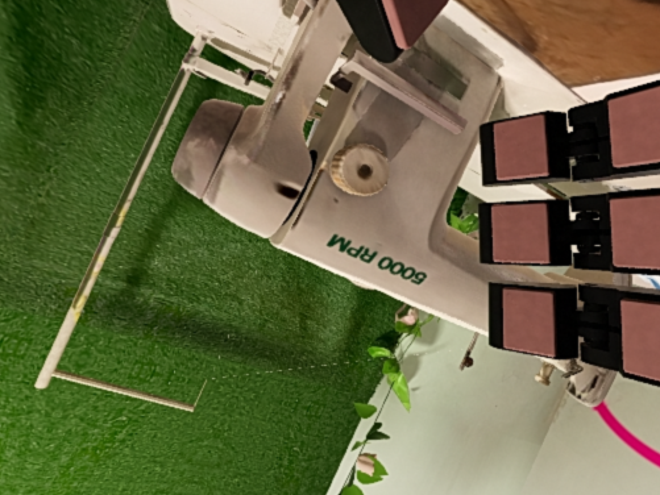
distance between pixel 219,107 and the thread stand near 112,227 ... 36.5 cm
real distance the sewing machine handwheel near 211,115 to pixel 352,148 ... 10.6 cm
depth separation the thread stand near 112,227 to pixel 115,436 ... 23.3 cm
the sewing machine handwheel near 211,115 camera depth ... 26.5 cm
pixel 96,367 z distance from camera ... 72.7 cm
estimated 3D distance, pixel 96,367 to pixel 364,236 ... 66.3 cm
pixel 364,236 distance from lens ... 30.7 cm
